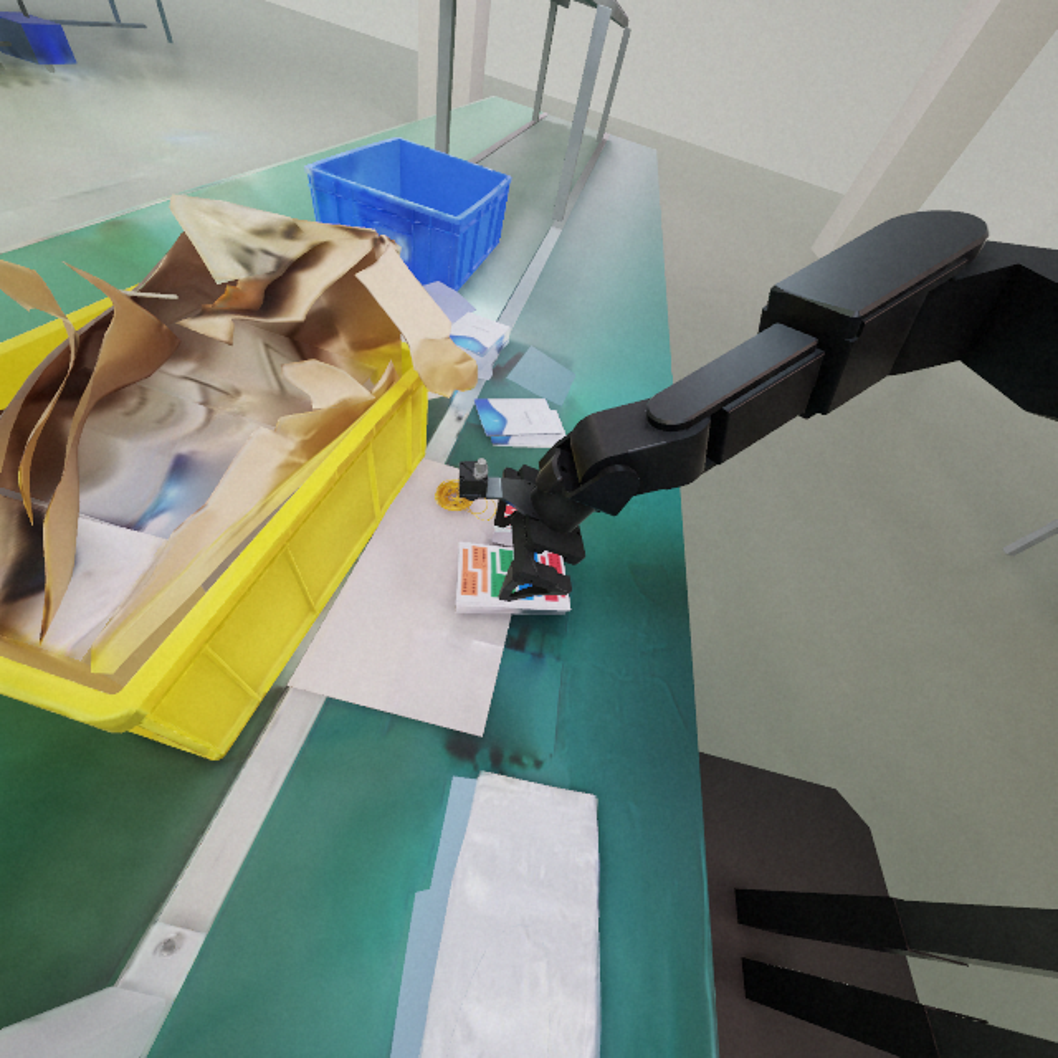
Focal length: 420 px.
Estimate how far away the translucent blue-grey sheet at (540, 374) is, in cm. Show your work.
Physical size ≈ 12.2 cm
Edge pixels: (519, 362), (568, 390)
Size in the image = sqrt((568 - 519)^2 + (390 - 362)^2) = 56 px
Distance from the camera = focal length * physical size / size in the image = 420 * 12.2 / 56 = 91.5 cm
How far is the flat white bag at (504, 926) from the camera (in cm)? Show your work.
Physical size ≈ 11.6 cm
Edge pixels: (448, 916), (590, 942)
Size in the image = sqrt((590 - 448)^2 + (942 - 916)^2) = 144 px
Distance from the camera = focal length * physical size / size in the image = 420 * 11.6 / 144 = 33.8 cm
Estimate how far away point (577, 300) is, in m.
1.156
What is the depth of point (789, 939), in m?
0.776
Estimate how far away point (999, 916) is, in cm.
44.2
